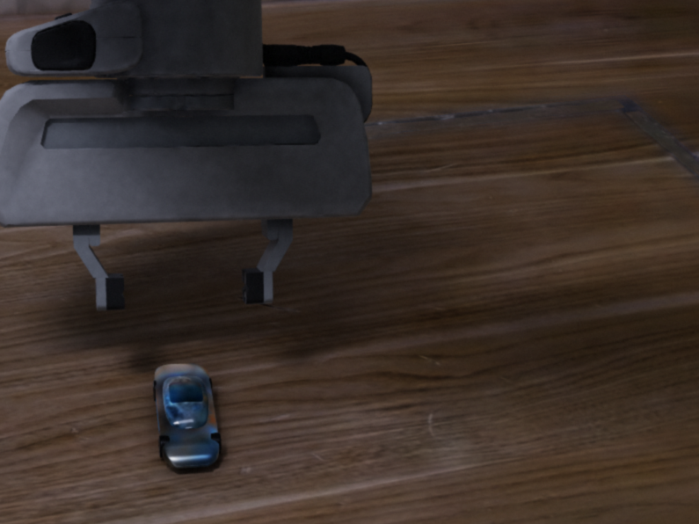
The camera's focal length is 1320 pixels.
Give the depth of the toy car at (186, 443) relative to the camera. Give it in cm. Just the number.
Answer:
67.3
Which one is closer up, point (110, 287) or point (457, 167)?
Answer:
point (110, 287)
From the camera, how far is point (513, 25)? Give it in cm. Just the number.
Answer:
120.7
Estimate how far from the lens point (41, 126) is. Give it in cm. Just the number.
Answer:
66.2
How far does the camera sit from point (392, 161)? Give it in cm. Just the number.
Answer:
96.9
